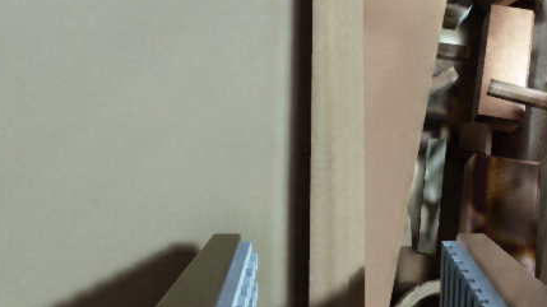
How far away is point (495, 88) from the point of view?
0.936 feet

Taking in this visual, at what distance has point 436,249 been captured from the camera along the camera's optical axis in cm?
32.1

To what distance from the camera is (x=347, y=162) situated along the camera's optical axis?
138 mm

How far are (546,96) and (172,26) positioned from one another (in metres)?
0.179

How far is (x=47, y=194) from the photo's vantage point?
147 millimetres

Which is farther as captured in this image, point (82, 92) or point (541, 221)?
point (541, 221)

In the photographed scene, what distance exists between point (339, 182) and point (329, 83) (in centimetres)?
2.0

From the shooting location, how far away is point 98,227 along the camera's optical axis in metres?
0.145

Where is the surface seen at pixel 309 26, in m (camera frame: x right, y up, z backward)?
(0.008, 0.027, -0.154)

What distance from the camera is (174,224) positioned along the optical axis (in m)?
0.144

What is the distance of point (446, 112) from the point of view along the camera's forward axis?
1.109 ft

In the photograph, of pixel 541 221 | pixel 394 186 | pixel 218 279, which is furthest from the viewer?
pixel 541 221

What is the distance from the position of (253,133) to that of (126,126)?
2.6cm

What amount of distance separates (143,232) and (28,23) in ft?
0.171

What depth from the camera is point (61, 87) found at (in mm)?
153

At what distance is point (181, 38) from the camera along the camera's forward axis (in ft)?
0.508

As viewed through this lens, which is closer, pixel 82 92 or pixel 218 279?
pixel 218 279

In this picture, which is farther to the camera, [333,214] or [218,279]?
[333,214]

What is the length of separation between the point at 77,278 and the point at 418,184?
0.214m

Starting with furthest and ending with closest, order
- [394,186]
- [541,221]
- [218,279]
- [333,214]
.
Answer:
[541,221] > [394,186] > [333,214] > [218,279]

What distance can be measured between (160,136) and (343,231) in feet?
0.140

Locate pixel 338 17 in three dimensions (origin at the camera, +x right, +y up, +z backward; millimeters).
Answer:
(13, 27, -146)

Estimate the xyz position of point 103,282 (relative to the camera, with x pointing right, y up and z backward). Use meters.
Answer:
(-0.032, -0.025, -0.142)
